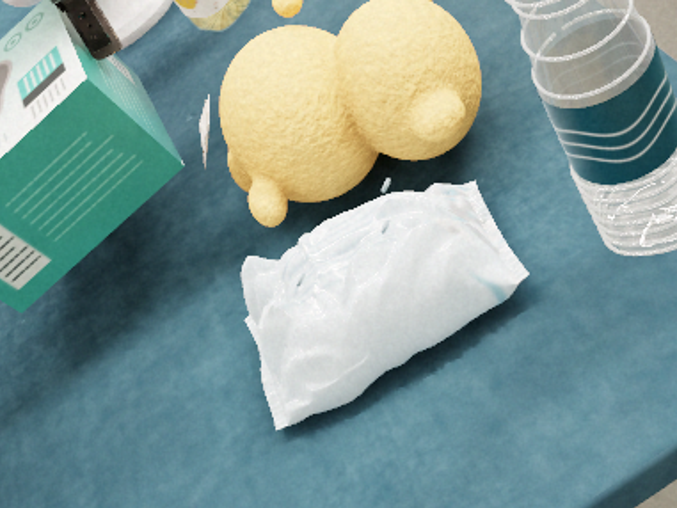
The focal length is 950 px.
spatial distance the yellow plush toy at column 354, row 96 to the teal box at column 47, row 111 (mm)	205
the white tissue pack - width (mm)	100
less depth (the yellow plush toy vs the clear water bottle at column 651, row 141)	clear water bottle
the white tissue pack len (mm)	167
